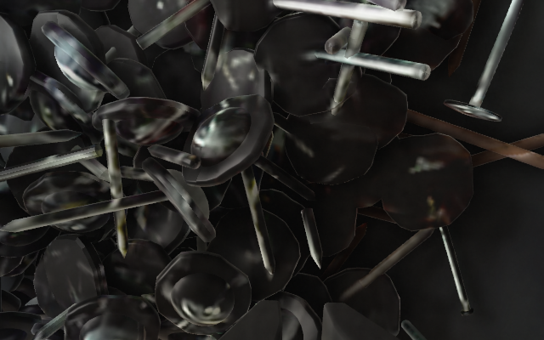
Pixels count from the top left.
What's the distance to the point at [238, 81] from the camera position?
5.6 inches.
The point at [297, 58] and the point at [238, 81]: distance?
0.7 inches.
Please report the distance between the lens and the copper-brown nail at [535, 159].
5.7 inches.
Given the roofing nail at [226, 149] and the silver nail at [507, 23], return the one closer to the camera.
The roofing nail.
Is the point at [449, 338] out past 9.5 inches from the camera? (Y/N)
N.
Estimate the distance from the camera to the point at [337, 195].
6.4 inches.
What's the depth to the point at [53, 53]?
5.4 inches.
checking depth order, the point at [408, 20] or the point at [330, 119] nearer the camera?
The point at [408, 20].
